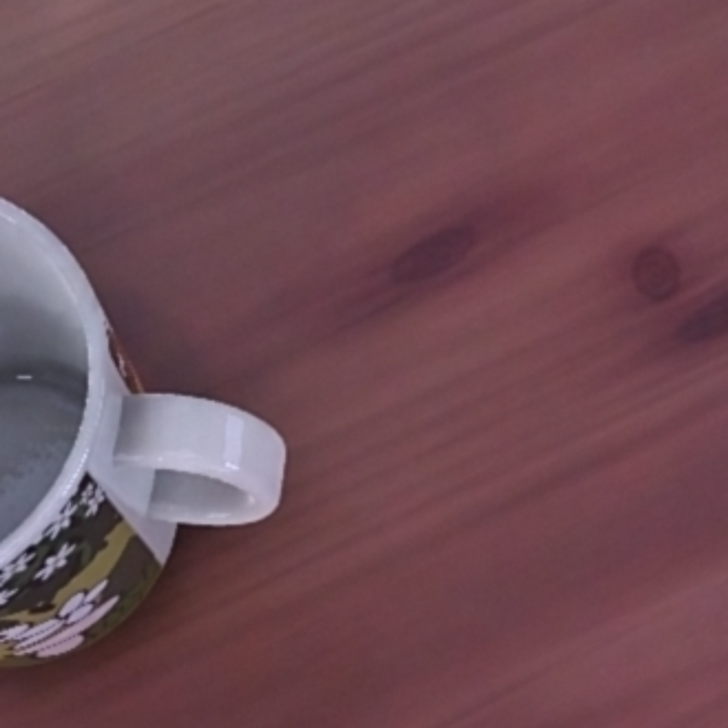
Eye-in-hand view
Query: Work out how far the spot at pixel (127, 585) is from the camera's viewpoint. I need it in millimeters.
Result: Approximately 311 millimeters.
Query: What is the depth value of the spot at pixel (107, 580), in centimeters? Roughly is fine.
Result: 30 centimeters or so.
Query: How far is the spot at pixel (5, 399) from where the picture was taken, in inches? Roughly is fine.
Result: Depth: 14 inches.
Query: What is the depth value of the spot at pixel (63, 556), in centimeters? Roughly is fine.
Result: Maybe 27 centimeters.
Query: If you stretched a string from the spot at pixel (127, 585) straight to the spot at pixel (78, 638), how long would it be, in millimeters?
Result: Close to 16 millimeters.
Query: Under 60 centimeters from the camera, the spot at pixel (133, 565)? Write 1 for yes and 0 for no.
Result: 1
